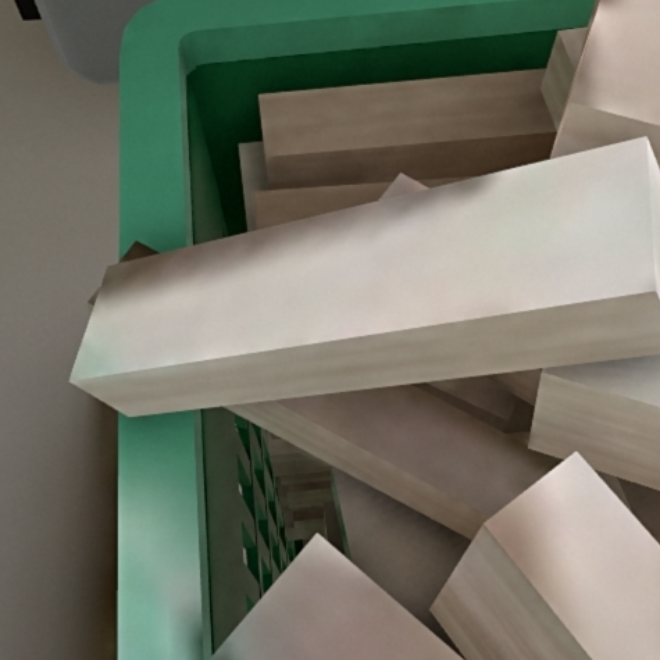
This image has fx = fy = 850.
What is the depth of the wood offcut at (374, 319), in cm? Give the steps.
Real span ~ 2.9 cm
Endpoints: (361, 205), (383, 387)
Apparent span = sqrt((383 - 361)**2 + (387 - 205)**2) = 183 px
Depth = focal length * real span / apparent span = 850 * 2.9 / 183 = 13.5 cm
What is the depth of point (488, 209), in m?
0.12
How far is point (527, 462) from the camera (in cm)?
17.5
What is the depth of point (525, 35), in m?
0.26
